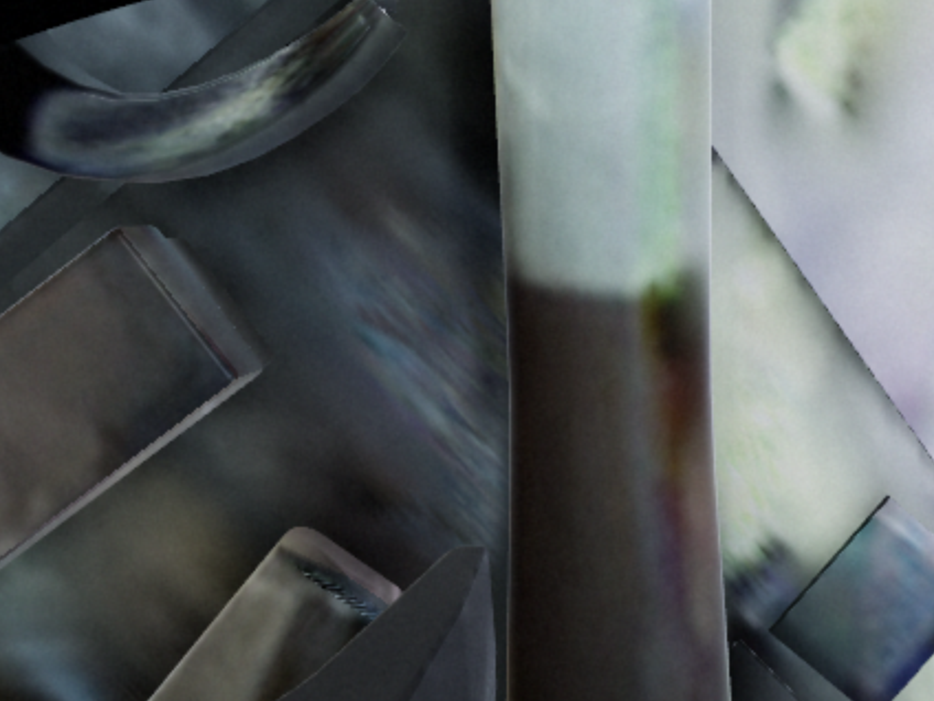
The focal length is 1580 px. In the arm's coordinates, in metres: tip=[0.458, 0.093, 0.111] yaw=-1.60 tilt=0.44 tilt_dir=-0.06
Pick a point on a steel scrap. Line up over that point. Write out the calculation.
Steel scrap: pixel (884, 600)
Where the gripper would land: (707, 492)
Error right in the picture ≈ 0.026 m
Error up in the picture ≈ -0.019 m
Picture right, in the arm's axes = (cos(yaw), sin(yaw)) = (cos(-1.60), sin(-1.60)) = (-0.029, -1.000)
Picture up, in the arm's axes = (-sin(yaw), cos(yaw)) = (1.000, -0.029)
Move = error right * picture right + error up * picture up = 0.026 * (-0.029, -1.000) + (-0.019) * (1.000, -0.029) = (-0.020, -0.025) m
New position = tip + move = (0.458, 0.093) + (-0.020, -0.025) = (0.438, 0.068) m
Distance to move = sqrt((-0.020)^2 + (-0.025)^2) = 0.032 m
Lined up before the move (within 0.02 m)? 0.032 >= 0.02, so no
